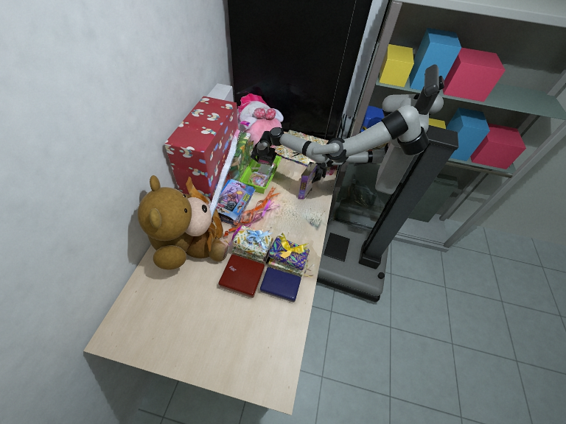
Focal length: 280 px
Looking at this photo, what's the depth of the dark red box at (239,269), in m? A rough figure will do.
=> 1.1
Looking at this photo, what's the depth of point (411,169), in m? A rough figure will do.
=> 1.3
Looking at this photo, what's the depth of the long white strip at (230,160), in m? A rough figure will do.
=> 1.3
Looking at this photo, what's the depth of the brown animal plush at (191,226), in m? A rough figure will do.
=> 1.0
